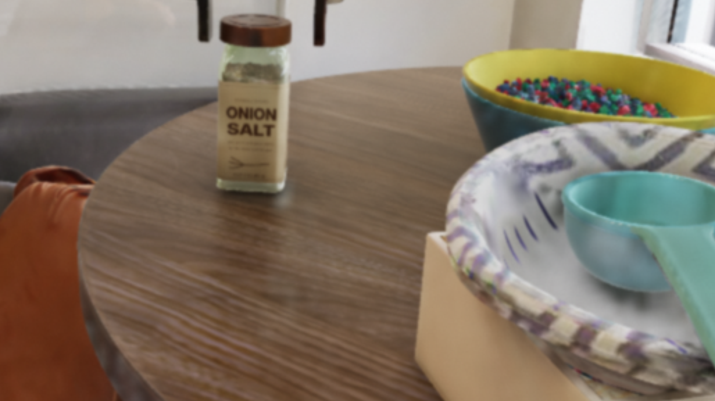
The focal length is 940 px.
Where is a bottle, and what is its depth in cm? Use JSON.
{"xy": [260, 74], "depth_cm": 57.6}
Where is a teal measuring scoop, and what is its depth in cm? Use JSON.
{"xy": [625, 246], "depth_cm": 33.3}
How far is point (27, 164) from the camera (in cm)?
176.7
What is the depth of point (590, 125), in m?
0.394
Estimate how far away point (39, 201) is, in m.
1.139
